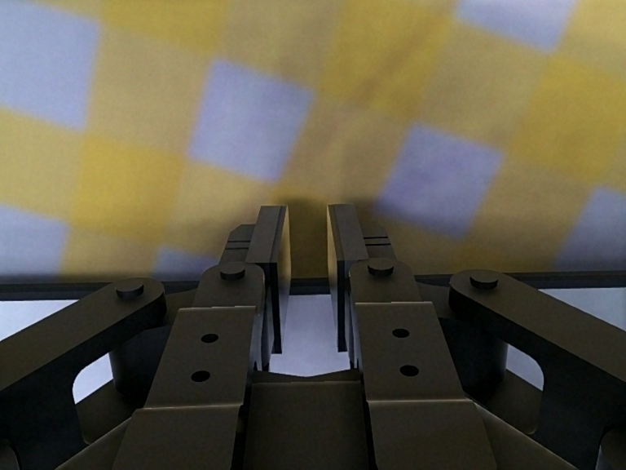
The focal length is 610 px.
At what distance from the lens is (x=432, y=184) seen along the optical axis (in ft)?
0.547

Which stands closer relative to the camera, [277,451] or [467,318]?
[277,451]

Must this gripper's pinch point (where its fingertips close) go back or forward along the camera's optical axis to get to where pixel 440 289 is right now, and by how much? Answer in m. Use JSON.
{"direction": "back", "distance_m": 0.036}

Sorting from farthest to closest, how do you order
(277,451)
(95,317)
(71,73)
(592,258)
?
(592,258) > (71,73) > (95,317) > (277,451)

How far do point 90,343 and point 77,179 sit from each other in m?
0.081

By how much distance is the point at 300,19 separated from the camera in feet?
0.493

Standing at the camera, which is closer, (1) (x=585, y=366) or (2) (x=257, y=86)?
(1) (x=585, y=366)

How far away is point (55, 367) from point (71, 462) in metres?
0.022

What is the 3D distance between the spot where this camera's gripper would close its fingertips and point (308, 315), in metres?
0.022

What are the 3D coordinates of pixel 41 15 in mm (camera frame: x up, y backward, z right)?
(54, -150, -67)

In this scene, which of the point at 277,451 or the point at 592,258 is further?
the point at 592,258

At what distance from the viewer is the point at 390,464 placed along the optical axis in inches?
2.38

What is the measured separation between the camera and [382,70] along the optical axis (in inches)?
6.10

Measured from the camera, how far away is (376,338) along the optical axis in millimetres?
86

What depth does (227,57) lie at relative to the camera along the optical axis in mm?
154

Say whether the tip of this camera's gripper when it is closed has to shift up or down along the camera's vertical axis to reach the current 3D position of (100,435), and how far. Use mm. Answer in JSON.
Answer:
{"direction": "down", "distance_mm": 31}

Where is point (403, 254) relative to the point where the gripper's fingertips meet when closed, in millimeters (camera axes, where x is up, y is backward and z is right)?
(-2, -19, 27)

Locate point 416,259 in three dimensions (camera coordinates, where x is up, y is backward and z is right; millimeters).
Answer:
(-7, -175, 30)

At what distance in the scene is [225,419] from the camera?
0.067 meters

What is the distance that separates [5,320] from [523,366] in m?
0.146

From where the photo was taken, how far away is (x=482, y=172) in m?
0.165

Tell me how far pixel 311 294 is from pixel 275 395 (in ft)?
0.265

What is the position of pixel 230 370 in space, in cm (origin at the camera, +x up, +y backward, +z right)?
(-1.8, -8.0, -1.1)

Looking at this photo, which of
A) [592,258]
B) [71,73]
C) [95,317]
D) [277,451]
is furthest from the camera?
[592,258]

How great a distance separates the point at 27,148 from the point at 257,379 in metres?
0.109

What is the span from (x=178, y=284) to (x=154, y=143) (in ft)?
0.126

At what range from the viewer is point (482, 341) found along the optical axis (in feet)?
0.359
